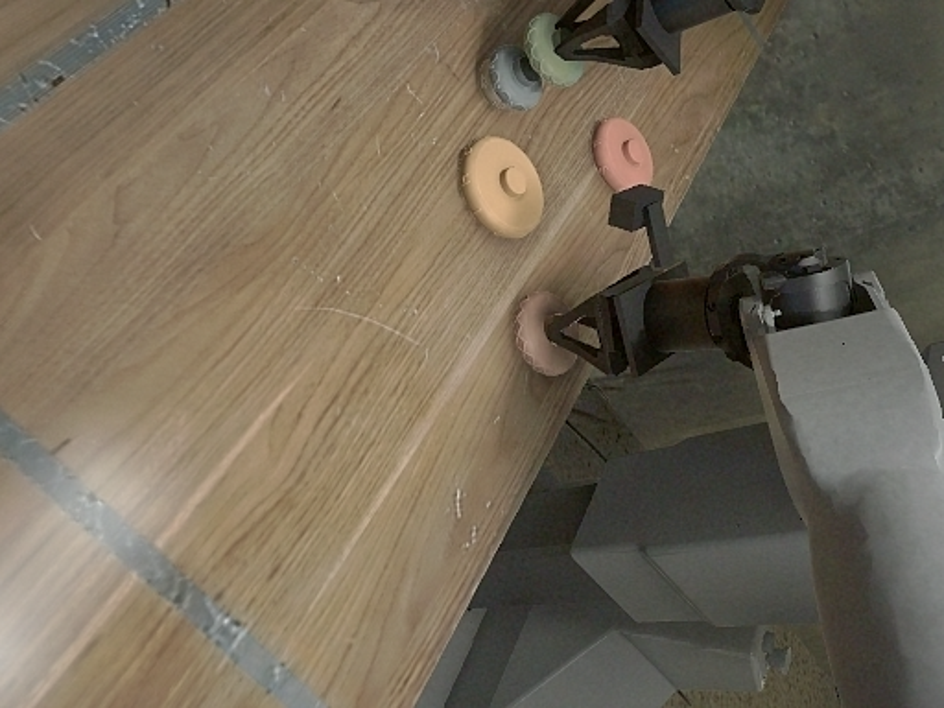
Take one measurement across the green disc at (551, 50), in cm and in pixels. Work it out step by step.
True span ~ 6.5 cm
Edge pixels: (536, 15), (567, 86)
Span in pixels = sqrt((567 - 536)**2 + (86 - 15)**2) = 77 px
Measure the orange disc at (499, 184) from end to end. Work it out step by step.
True span ~ 9.2 cm
Edge pixels: (472, 143), (530, 231)
Span in pixels = sqrt((530 - 472)**2 + (231 - 143)**2) = 105 px
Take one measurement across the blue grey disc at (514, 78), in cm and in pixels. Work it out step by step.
True span ~ 6.0 cm
Edge pixels: (496, 48), (531, 106)
Span in pixels = sqrt((531 - 496)**2 + (106 - 48)**2) = 68 px
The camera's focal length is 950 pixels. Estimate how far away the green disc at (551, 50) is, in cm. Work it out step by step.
Depth = focal length * true span / span in pixels = 950 * 6.5 / 77 = 80.2 cm
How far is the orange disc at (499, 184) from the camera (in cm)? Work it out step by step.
Depth = focal length * true span / span in pixels = 950 * 9.2 / 105 = 83.2 cm
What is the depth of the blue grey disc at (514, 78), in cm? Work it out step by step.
Depth = focal length * true span / span in pixels = 950 * 6.0 / 68 = 83.8 cm
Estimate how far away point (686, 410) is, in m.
2.16
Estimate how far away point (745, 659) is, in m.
1.28
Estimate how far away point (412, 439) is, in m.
0.72
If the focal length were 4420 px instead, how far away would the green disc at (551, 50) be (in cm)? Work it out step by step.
Depth = focal length * true span / span in pixels = 4420 * 6.5 / 77 = 373.1 cm
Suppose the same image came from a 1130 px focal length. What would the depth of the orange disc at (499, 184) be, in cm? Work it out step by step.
Depth = focal length * true span / span in pixels = 1130 * 9.2 / 105 = 99.0 cm
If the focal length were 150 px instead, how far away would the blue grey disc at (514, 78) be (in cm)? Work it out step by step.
Depth = focal length * true span / span in pixels = 150 * 6.0 / 68 = 13.2 cm
